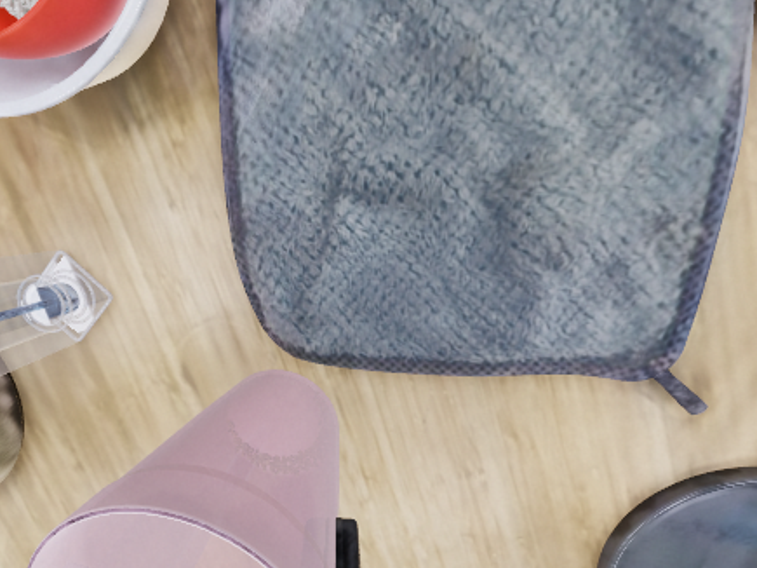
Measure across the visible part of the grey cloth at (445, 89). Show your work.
Physical size ≈ 21.9 cm
Edges: (217, 76), (746, 107)
Size in the image = √((746 − 217)² + (107 − 76)²) = 530 px
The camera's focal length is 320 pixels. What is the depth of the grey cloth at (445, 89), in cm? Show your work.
Depth = focal length × physical size / size in the image = 320 × 21.9 / 530 = 13.2 cm
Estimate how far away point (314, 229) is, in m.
0.162
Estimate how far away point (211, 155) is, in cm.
16.8
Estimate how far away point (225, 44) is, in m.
0.151
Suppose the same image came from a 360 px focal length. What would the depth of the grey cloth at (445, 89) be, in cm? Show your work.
Depth = focal length × physical size / size in the image = 360 × 21.9 / 530 = 14.9 cm
